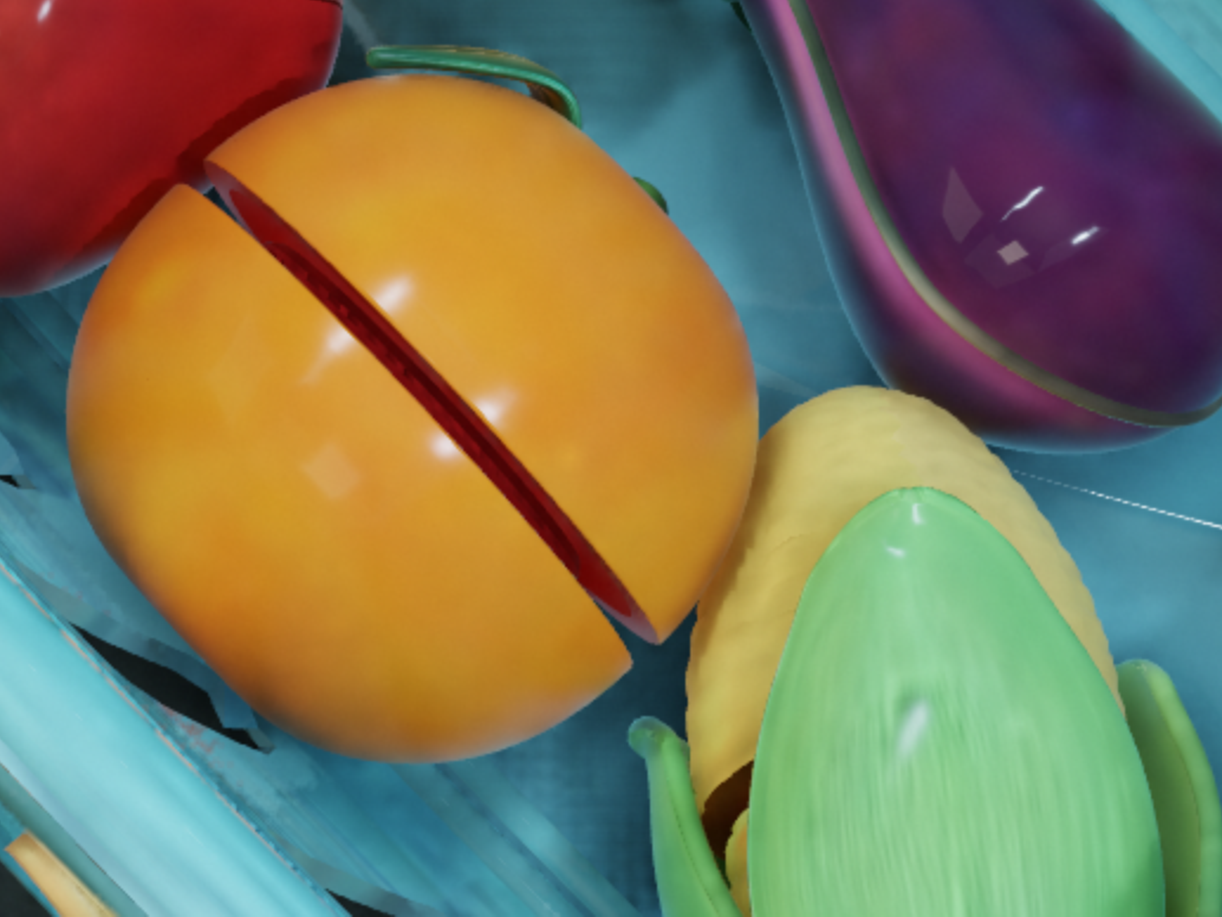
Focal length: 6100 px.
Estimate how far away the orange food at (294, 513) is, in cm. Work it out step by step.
Physical size ≈ 5.2 cm
Endpoints: (92, 296), (511, 746)
Size in pixels = √((511 − 92)² + (746 − 296)²) = 615 px
Distance = focal length × physical size / size in pixels = 6100 × 5.2 / 615 = 51.6 cm
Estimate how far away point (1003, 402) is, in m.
0.53
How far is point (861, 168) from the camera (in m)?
0.53
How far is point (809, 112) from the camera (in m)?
0.54
